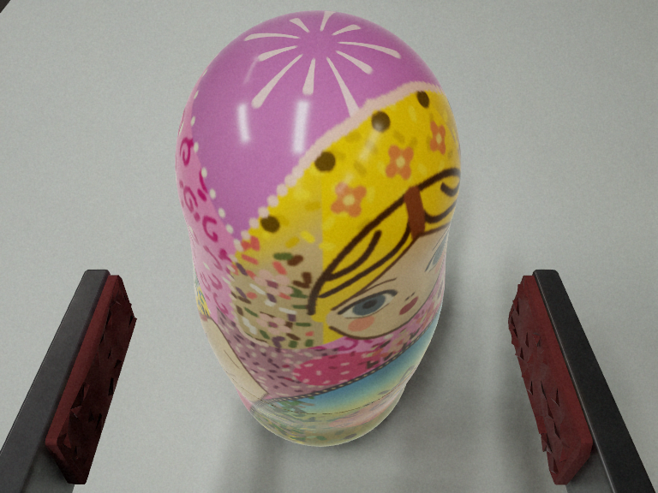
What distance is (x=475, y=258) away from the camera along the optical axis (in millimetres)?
283

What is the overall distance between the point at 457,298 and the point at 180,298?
0.131 m

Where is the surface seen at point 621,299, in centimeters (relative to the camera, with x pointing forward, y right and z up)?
(27.2, 13.9, -2.5)

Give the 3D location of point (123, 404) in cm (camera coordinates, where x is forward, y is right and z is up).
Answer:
(24.3, -8.7, -6.7)

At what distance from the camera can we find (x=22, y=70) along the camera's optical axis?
1.147 feet

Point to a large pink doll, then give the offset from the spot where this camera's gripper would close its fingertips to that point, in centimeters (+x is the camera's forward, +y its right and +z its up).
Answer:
(355,213), offset (-2.5, 0.7, 1.8)

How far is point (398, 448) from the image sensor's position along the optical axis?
235 millimetres

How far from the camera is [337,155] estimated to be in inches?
3.98

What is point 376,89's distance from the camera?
10.3 cm

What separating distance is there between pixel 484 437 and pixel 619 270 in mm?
112

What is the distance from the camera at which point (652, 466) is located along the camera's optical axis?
0.232 m

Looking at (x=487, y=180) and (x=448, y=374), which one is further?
(x=487, y=180)

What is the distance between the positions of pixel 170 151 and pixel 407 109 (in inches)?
9.30

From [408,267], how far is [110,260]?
0.202m

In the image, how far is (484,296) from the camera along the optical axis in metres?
0.272

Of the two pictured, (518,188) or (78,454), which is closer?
(78,454)

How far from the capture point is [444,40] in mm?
368

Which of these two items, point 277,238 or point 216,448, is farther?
point 216,448
